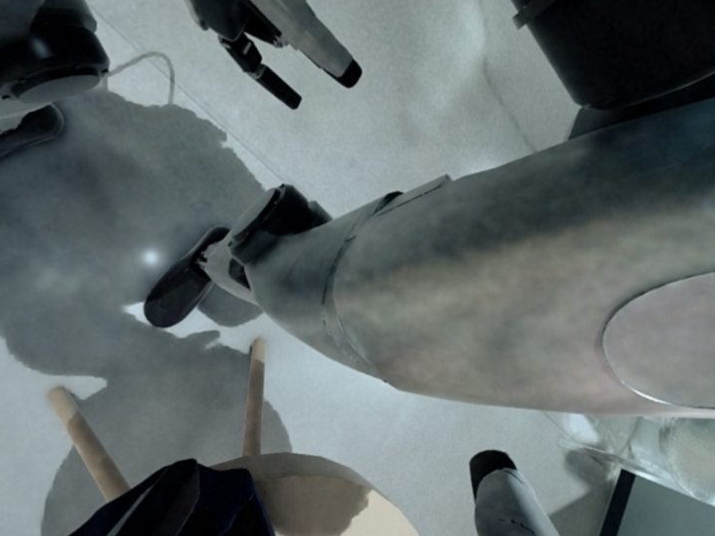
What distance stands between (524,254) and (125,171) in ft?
2.238

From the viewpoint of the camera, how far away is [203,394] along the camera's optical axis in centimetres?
66.9

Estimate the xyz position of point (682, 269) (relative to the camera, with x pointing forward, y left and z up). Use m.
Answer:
(0.086, -0.074, 0.000)

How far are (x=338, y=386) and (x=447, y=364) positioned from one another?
70.0cm

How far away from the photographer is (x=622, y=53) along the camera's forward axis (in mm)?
90

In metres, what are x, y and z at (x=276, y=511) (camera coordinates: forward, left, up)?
(0.265, 0.057, -0.171)

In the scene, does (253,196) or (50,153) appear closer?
(50,153)

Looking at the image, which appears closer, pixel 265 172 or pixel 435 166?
pixel 265 172

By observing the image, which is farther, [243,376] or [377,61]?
[377,61]

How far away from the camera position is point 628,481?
4.335 feet

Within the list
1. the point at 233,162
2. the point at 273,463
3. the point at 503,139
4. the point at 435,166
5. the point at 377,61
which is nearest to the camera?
the point at 273,463

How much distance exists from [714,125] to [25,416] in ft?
2.544

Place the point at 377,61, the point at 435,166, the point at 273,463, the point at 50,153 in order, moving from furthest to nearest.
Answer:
the point at 435,166
the point at 377,61
the point at 50,153
the point at 273,463

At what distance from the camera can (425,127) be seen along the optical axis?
92.9 centimetres

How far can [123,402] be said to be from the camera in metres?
0.608

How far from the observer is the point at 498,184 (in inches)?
4.85

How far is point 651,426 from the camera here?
1.468 meters

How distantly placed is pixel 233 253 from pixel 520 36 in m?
1.181

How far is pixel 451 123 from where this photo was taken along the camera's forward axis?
0.971 meters

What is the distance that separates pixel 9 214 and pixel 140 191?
0.175 m

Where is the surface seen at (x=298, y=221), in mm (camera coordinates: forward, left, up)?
(329, 52, 41)

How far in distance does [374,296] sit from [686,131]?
0.101 meters

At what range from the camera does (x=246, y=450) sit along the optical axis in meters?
0.472
